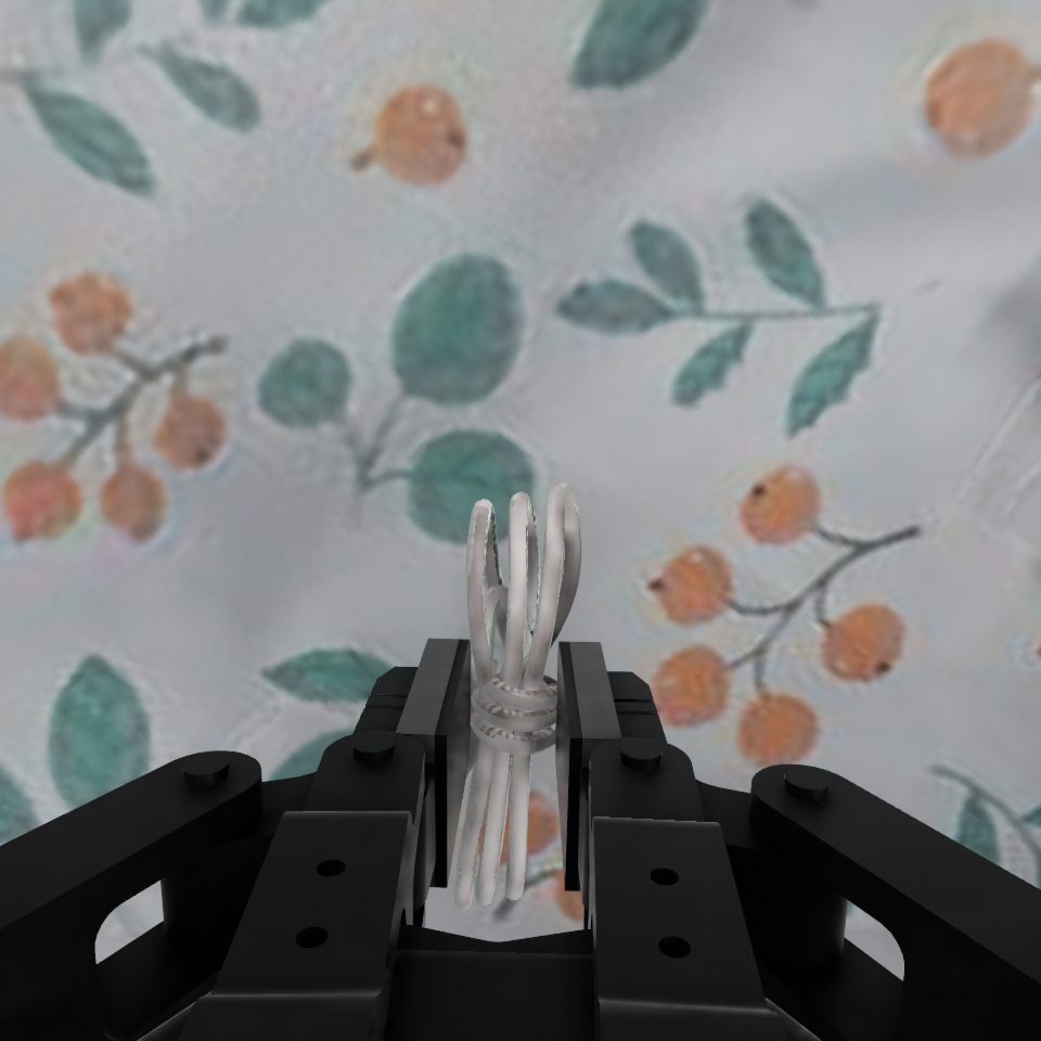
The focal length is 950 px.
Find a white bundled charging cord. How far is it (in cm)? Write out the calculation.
Pixel: (493, 722)
Edge pixels: (511, 899), (525, 493)
Size in the image = √((525 − 511)² + (899 − 493)²) = 406 px
Actual size ≈ 6.8 cm
Distance = focal length × actual size / size in the image = 950 × 6.8 / 406 = 15.9 cm
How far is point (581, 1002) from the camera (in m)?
0.075
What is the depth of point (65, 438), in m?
0.228
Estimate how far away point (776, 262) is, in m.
0.218
